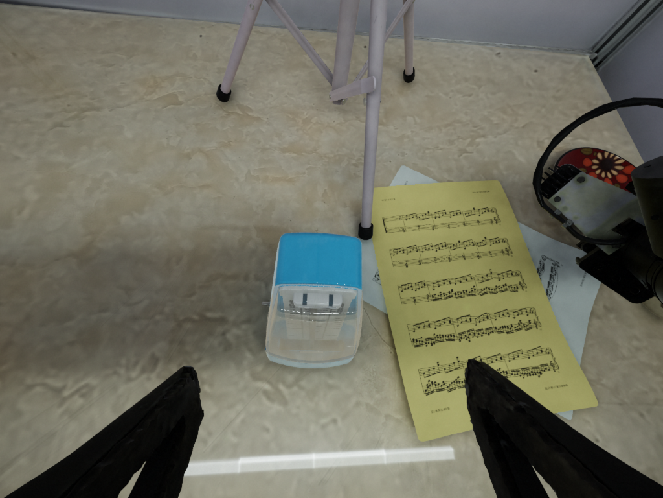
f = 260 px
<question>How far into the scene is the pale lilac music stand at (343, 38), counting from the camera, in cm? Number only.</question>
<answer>26.8</answer>
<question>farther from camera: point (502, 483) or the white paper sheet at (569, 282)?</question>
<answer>white paper sheet at (569, 282)</answer>
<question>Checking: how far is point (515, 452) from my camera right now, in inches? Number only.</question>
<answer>3.0</answer>
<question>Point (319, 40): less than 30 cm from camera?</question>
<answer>no</answer>
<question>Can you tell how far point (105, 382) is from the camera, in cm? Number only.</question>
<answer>26.0</answer>
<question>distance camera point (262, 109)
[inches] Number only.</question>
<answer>15.8</answer>
